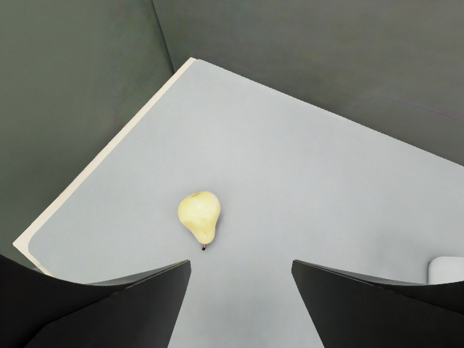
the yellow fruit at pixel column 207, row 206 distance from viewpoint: 23.8 centimetres.
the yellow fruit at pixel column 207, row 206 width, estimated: 6.4 centimetres.
